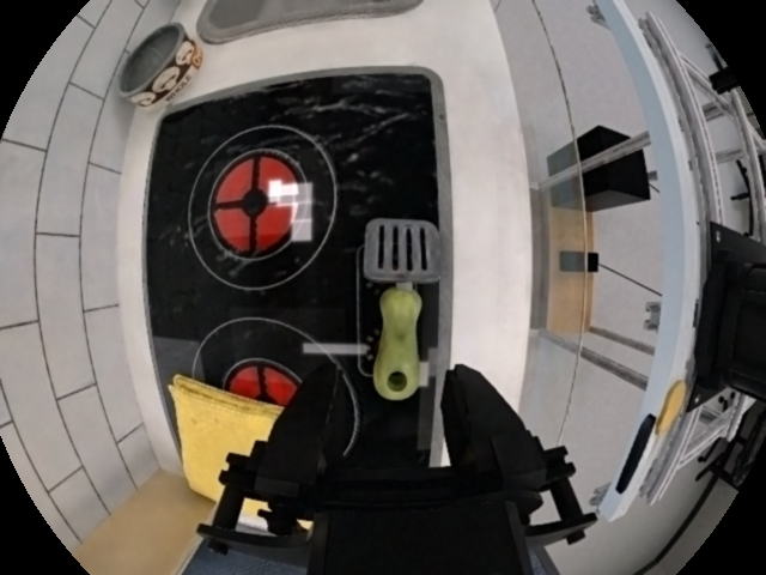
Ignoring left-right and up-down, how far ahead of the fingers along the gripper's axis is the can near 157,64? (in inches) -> Looks like 3.3 in.
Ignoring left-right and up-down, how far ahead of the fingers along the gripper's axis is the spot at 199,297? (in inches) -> Looks like 1.8 in.
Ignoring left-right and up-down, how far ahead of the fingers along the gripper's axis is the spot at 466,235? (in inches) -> Looks like 2.4 in.
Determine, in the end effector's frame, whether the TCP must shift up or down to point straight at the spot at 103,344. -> For pointing at the spot at 103,344, the required vertical shift in gripper coordinates is down.
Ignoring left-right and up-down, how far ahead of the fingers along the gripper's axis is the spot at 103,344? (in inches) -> Looks like 0.8 in.
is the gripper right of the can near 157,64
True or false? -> True.
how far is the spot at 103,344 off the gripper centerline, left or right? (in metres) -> 0.201 m to the left or so.
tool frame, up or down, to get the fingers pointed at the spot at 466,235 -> In the end effector's frame, pointing straight at the spot at 466,235 requires the gripper to move up.
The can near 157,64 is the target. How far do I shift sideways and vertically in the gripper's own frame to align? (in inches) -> The gripper should go 6.3 in to the left and 6.7 in up.
